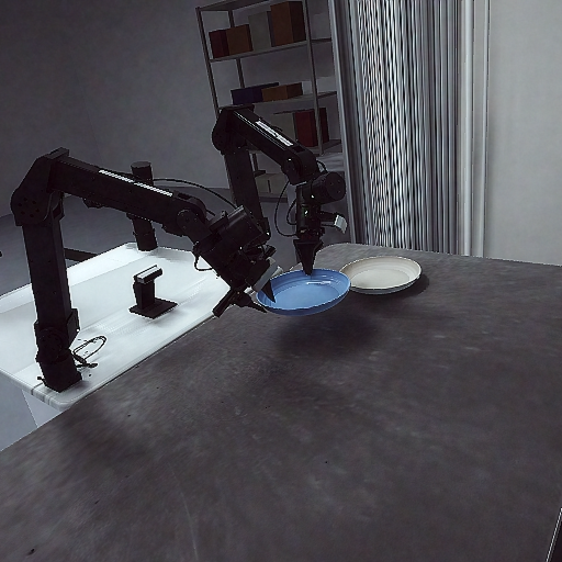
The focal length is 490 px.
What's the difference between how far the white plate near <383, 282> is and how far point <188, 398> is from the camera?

312 mm

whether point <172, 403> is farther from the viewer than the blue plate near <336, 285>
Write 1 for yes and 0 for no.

0

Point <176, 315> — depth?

1184 mm

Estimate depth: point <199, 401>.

861 mm

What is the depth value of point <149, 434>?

799 mm

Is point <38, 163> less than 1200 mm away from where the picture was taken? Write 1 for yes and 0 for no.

1

